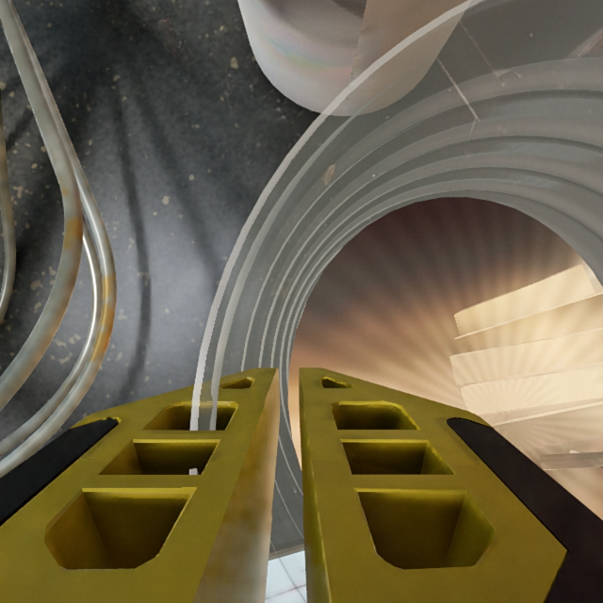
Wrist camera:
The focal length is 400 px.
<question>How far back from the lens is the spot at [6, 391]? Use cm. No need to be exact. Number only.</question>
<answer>11</answer>
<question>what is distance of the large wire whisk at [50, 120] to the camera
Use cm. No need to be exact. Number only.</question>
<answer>15</answer>
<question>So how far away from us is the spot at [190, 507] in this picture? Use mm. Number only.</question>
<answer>37</answer>
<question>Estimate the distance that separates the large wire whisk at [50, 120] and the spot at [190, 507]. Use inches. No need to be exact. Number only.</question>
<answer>6</answer>
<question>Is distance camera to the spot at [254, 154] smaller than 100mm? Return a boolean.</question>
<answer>False</answer>
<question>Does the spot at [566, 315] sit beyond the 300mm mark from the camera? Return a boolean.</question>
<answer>False</answer>
